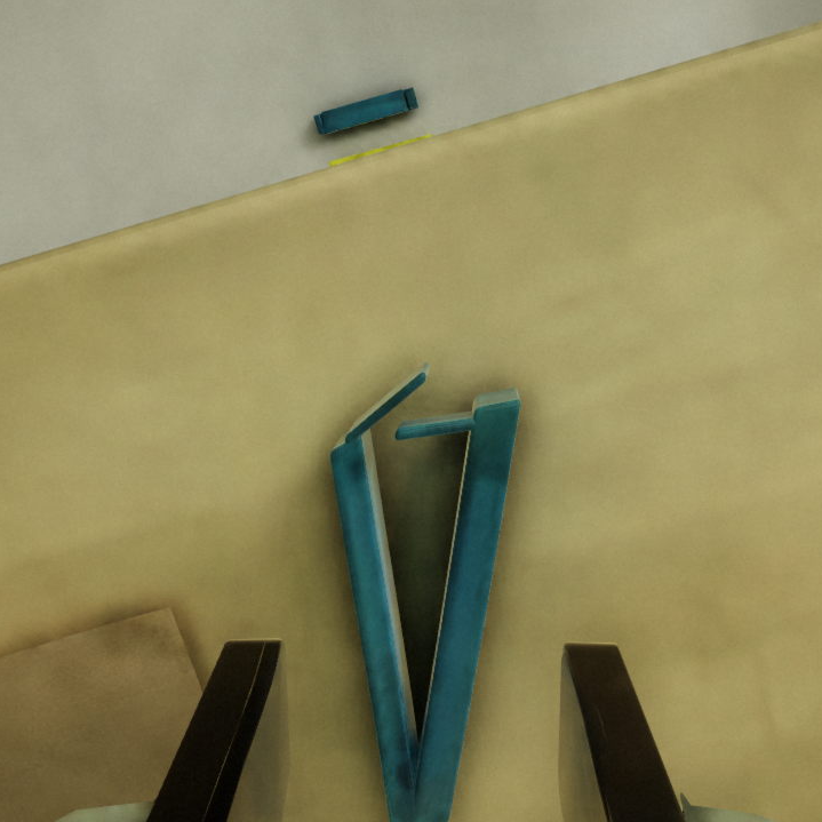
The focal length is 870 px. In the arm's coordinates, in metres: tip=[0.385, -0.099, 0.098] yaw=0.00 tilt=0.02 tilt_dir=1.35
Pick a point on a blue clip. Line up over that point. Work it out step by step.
Blue clip: at (412, 775)
Going straight down, the gripper lands at: (423, 595)
Offset right in the image ≈ -0.002 m
Offset up in the image ≈ -0.024 m
Image right, in the arm's axes = (cos(yaw), sin(yaw)) = (cos(0.00), sin(0.00)) = (1.000, 0.000)
Image up, in the arm's axes = (-sin(yaw), cos(yaw)) = (0.000, 1.000)
Move = offset right × image right + offset up × image up = -0.002 × (1.000, 0.000) + (-0.024) × (0.000, 1.000) = (-0.002, -0.024) m
New position = tip + move = (0.385, -0.099) + (-0.002, -0.024) = (0.383, -0.123) m
Length of the move = √((-0.002)² + (-0.024)²) = 0.024 m
Lined up before the move (within 0.02 m)? 0.024 ≥ 0.02, so no
